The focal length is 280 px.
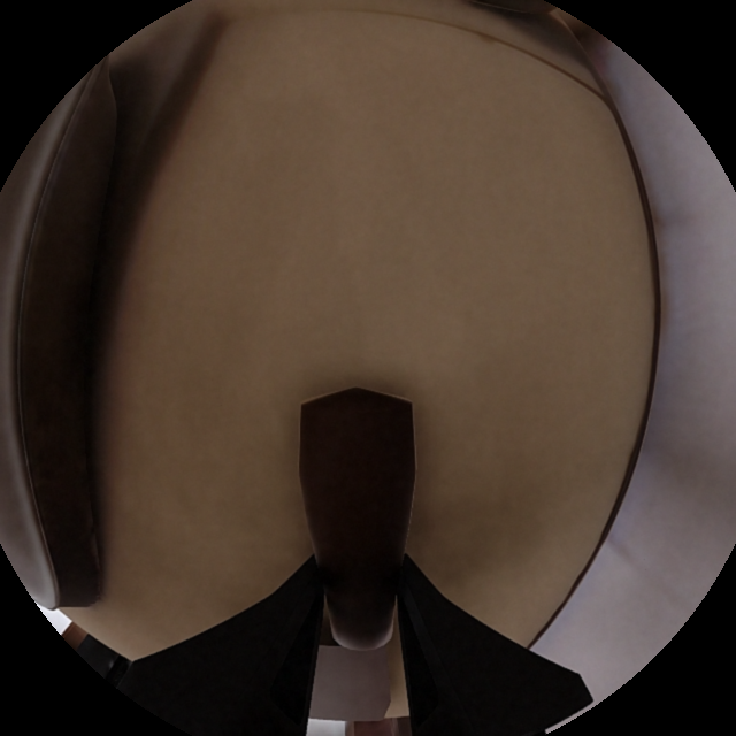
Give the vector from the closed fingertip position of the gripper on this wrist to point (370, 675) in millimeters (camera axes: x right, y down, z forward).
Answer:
(4, 99, 3)

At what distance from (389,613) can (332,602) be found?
2.1 cm

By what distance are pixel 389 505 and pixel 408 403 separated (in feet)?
0.079

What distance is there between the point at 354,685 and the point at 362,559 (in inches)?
5.70

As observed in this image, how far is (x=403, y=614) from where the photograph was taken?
0.210 feet

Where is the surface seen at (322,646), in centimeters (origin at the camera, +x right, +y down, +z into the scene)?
(-2.1, 12.8, 8.2)

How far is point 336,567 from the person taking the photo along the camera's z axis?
0.205ft

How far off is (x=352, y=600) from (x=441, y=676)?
0.046 meters

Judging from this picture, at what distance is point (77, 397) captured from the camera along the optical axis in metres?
0.075

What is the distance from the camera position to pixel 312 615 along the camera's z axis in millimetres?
63

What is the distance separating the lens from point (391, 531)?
6.1 centimetres

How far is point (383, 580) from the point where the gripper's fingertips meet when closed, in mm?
23

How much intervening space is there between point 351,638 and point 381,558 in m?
0.054

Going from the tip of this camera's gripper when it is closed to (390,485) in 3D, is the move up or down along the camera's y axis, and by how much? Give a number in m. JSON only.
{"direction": "up", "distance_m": 0.045}

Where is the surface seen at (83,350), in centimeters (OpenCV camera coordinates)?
(-12.3, -0.8, 7.6)

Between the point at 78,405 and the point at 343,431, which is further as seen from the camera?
the point at 78,405

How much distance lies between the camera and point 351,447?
0.056 meters

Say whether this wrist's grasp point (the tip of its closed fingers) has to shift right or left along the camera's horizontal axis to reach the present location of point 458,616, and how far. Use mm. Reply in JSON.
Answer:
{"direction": "right", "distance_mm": 22}

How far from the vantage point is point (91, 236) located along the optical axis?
0.068m

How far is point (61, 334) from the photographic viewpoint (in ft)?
0.201

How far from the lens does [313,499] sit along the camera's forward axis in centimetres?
6.0

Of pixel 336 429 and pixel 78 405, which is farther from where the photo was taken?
pixel 78 405

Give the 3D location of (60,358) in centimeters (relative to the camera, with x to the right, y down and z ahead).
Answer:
(-12.1, -0.4, 6.2)
